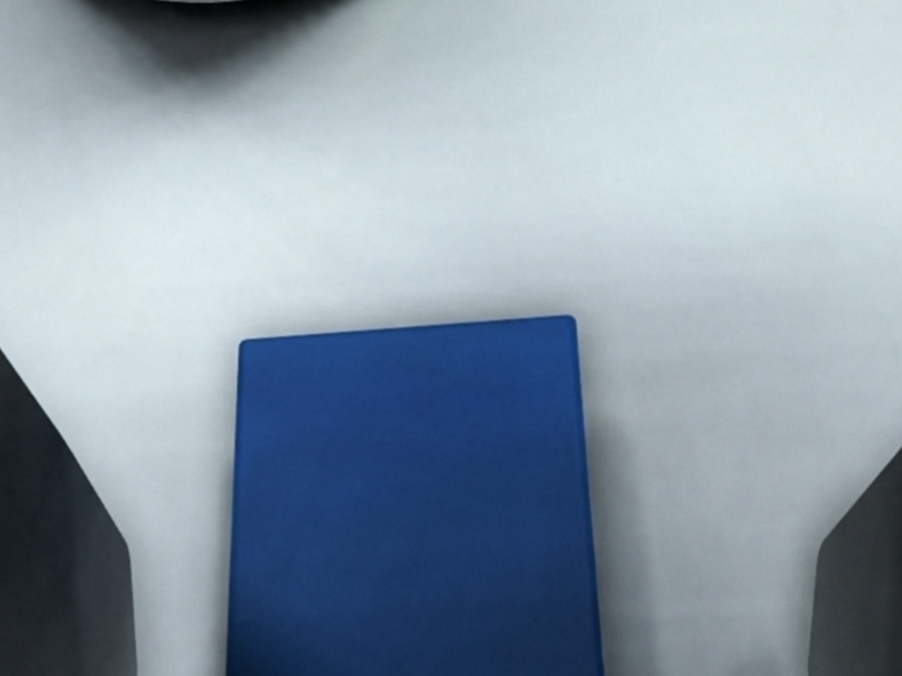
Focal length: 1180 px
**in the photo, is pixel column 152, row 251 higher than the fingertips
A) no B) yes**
B

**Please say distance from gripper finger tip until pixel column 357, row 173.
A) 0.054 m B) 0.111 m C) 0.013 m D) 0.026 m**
A

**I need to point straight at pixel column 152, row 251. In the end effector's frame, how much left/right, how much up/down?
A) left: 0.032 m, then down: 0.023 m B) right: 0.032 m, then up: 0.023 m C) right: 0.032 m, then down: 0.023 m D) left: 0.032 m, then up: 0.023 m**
D

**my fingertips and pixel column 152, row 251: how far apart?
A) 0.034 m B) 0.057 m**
B

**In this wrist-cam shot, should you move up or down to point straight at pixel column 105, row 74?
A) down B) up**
B

